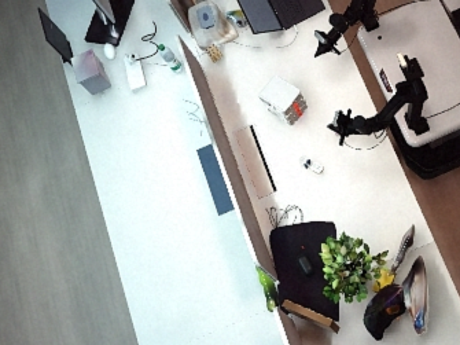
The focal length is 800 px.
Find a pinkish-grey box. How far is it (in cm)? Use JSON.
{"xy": [91, 79], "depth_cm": 404.4}
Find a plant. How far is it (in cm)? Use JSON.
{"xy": [346, 259], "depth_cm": 336.4}
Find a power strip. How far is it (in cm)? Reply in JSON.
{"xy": [139, 79], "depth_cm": 410.0}
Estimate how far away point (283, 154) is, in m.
3.792
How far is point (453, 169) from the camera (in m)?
4.337
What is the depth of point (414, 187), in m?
4.363
